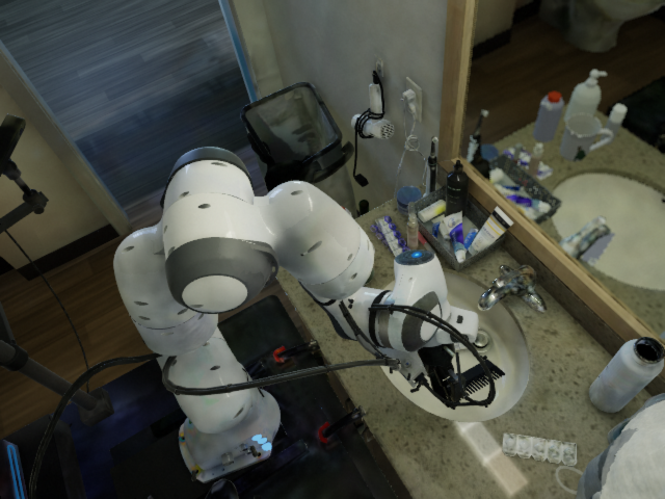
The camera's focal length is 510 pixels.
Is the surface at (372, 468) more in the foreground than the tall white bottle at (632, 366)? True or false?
False
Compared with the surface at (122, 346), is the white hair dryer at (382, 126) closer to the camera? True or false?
True
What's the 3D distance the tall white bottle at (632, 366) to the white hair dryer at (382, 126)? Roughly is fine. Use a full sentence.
The tall white bottle at (632, 366) and the white hair dryer at (382, 126) are 98 cm apart.
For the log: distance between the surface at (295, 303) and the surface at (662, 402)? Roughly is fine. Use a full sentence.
The direct distance between the surface at (295, 303) and the surface at (662, 402) works out to 93 cm.
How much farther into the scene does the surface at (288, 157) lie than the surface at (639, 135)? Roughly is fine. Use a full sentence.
The depth gap between the surface at (639, 135) and the farther surface at (288, 157) is 150 cm.
